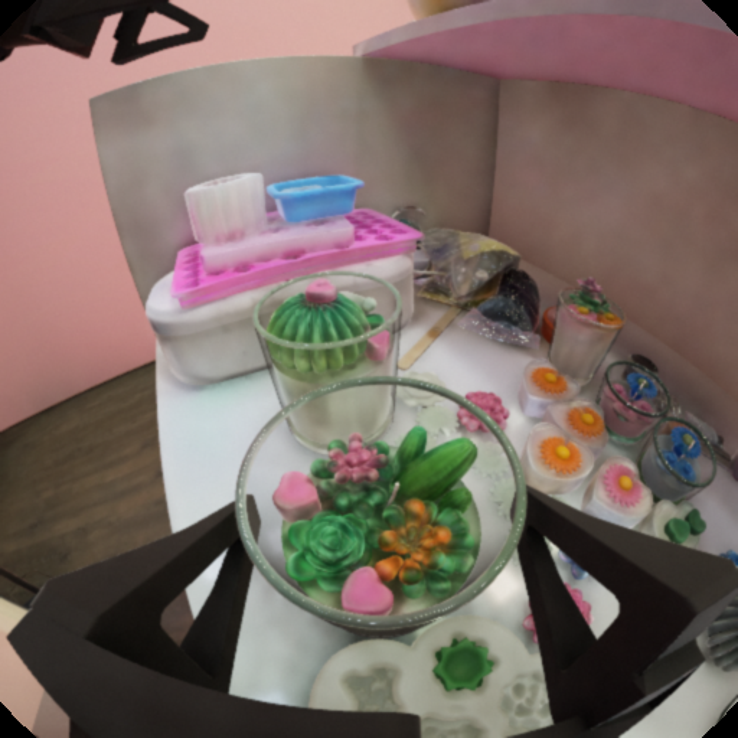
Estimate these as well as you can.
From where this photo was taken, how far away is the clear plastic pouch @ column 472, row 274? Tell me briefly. From the lens, the clear plastic pouch @ column 472, row 274 is about 32.4 cm away.
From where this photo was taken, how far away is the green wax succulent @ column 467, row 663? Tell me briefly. From the lens, the green wax succulent @ column 467, row 663 is about 9.8 cm away.
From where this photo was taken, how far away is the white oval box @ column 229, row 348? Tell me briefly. From the lens, the white oval box @ column 229, row 348 is about 24.5 cm away.
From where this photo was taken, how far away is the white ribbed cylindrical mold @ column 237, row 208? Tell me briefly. From the lens, the white ribbed cylindrical mold @ column 237, row 208 is about 22.1 cm away.
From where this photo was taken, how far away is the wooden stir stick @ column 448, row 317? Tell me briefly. From the lens, the wooden stir stick @ column 448, row 317 is about 32.0 cm away.
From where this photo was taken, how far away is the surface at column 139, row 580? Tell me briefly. From the lens, the surface at column 139, row 580 is about 4.7 cm away.
